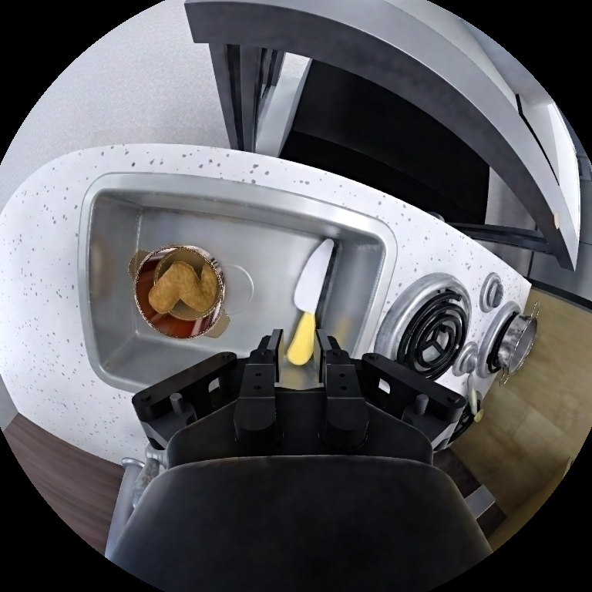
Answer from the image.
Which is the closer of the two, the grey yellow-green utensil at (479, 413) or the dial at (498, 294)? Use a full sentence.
In this photo, of the grey yellow-green utensil at (479, 413) and the dial at (498, 294), the one closer to the camera is the dial.
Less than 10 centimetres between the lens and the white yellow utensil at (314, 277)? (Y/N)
N
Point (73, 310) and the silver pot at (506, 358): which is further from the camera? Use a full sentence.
Between point (73, 310) and the silver pot at (506, 358), the object deeper in the scene is the silver pot at (506, 358).
